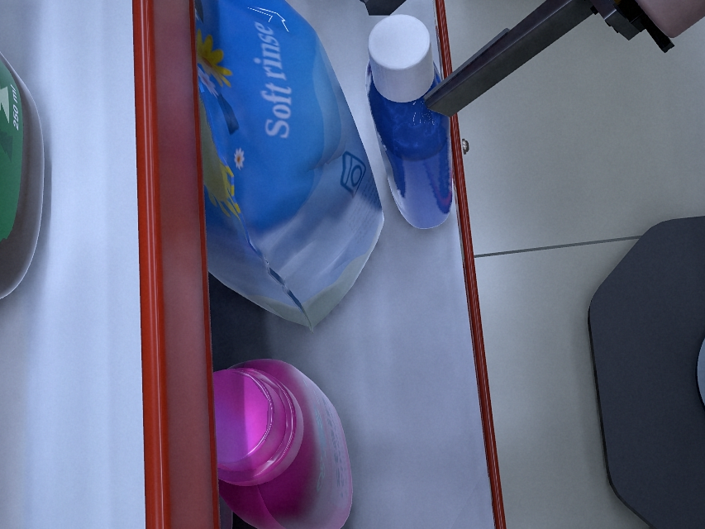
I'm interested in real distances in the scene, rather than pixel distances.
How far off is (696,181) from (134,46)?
1204 millimetres

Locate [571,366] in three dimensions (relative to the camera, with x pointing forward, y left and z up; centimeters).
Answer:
(130.2, -28.8, -13.4)

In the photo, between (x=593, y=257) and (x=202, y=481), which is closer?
(x=202, y=481)

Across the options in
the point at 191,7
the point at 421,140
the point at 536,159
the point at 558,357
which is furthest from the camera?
the point at 536,159

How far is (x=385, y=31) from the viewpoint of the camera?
1.534ft

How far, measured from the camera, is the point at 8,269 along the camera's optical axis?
10.30 inches

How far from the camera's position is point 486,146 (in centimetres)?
141.1

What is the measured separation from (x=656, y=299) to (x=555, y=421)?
202 mm

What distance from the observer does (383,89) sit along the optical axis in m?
0.486

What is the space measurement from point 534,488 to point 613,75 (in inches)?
23.44

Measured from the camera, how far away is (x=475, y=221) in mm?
1379

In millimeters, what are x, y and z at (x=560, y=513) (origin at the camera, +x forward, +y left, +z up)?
(1247, -262, -314)

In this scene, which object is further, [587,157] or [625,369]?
[587,157]

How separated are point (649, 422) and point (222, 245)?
88.9 cm

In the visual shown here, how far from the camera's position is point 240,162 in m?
0.420

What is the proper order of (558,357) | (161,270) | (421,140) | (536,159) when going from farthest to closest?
(536,159)
(558,357)
(421,140)
(161,270)

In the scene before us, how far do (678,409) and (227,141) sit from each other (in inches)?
37.89

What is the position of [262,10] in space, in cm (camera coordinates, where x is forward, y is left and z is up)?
(47.4, 4.3, 12.2)

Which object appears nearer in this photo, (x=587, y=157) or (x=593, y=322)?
(x=593, y=322)

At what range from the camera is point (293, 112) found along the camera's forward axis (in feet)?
1.504

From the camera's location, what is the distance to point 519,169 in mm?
1395

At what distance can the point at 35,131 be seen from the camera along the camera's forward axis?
0.906 feet

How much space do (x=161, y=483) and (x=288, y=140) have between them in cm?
24.2
